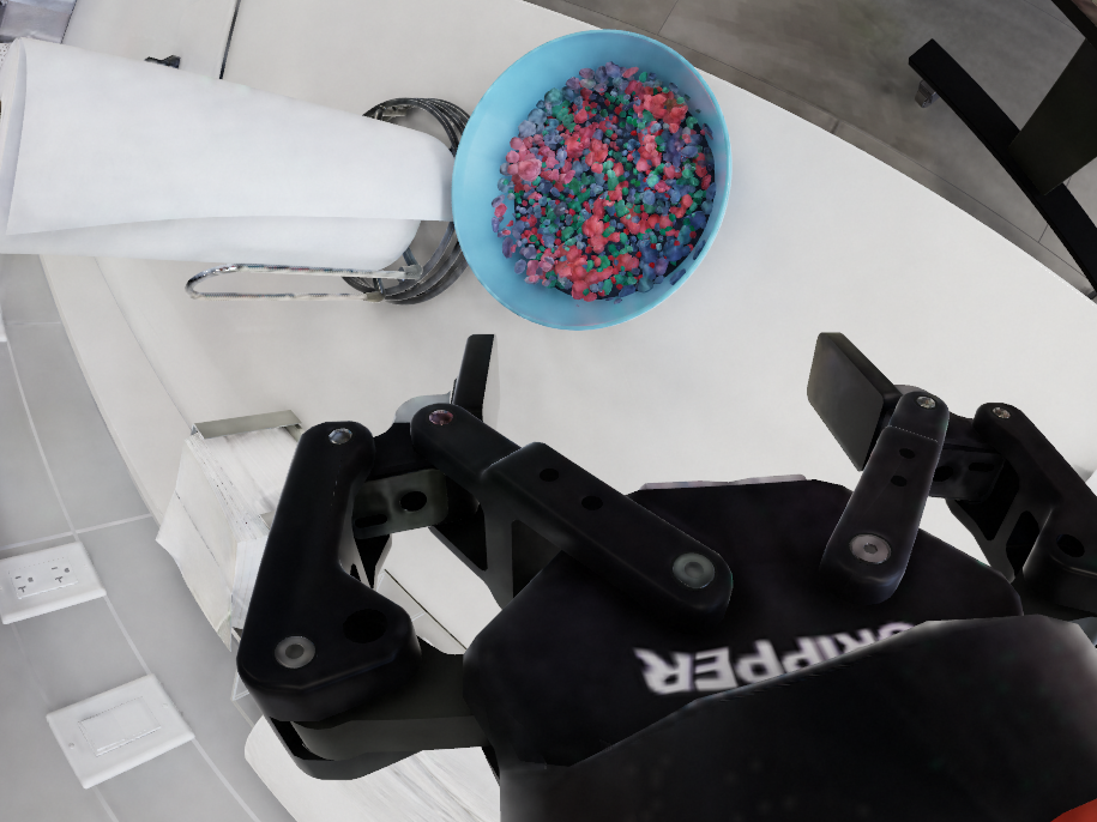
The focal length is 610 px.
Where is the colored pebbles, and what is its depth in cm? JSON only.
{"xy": [636, 158], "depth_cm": 35.3}
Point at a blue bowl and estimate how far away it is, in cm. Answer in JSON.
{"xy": [541, 309], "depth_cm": 35.9}
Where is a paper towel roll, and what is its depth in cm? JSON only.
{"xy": [333, 200], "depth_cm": 30.4}
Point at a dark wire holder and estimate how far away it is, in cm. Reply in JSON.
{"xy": [414, 277], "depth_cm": 41.4}
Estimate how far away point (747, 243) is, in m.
0.358
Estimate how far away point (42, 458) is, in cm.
47.3
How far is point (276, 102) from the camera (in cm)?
28.1
